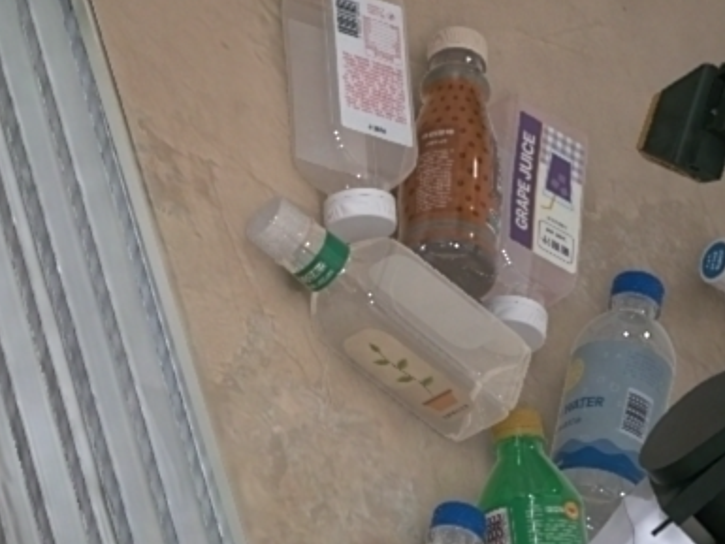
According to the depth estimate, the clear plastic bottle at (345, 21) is 2.02 metres from the camera.
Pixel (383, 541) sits 1.94 metres from the camera.
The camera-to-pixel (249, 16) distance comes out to 2.03 metres.
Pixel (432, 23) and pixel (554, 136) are 0.10 metres apart.
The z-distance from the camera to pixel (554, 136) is 2.10 metres.
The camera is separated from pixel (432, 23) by 2.13 metres.
